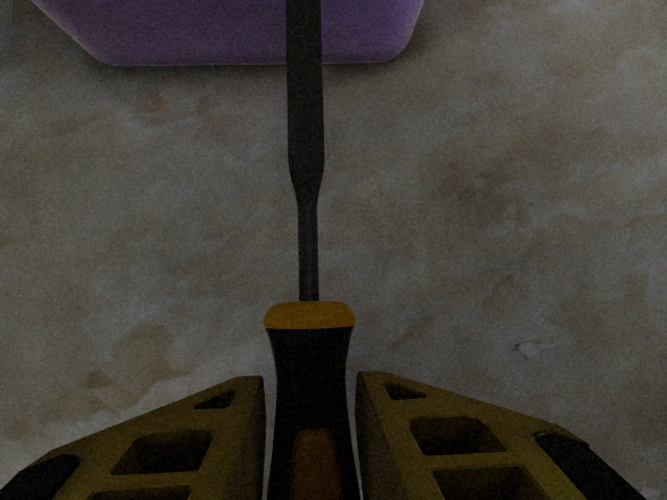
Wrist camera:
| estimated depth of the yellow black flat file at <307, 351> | 91 mm |
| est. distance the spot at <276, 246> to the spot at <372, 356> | 60 mm |
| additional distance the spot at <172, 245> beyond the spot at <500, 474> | 150 mm |
